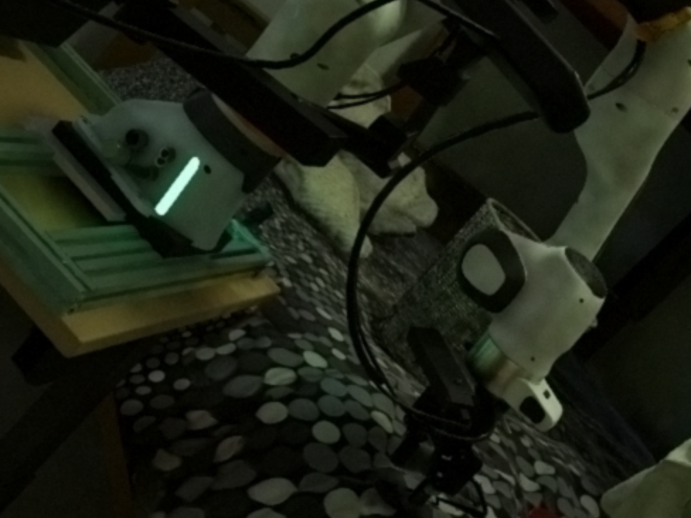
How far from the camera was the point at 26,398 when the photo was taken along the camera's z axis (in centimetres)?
260.2

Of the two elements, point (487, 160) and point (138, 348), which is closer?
point (138, 348)

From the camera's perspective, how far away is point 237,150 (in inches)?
54.32

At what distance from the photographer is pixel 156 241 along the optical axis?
137.7cm

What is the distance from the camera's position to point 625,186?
4.616ft

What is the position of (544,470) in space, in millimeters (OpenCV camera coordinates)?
(337, 359, 2033)

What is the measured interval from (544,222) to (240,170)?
199.3cm

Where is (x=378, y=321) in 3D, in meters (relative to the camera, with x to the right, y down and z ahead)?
(0.057, 0.109, 2.075)

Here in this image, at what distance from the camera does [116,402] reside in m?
1.627

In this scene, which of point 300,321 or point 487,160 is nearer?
point 300,321

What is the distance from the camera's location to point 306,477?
58.27 inches

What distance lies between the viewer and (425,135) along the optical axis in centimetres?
302.4

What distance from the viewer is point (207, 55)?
740 millimetres

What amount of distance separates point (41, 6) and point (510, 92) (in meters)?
1.693

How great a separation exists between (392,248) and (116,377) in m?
1.187

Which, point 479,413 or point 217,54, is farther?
point 479,413

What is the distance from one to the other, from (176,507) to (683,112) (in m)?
0.749

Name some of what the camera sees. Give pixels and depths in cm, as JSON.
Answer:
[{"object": "pale cloth", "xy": [653, 503], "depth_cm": 126.9}]
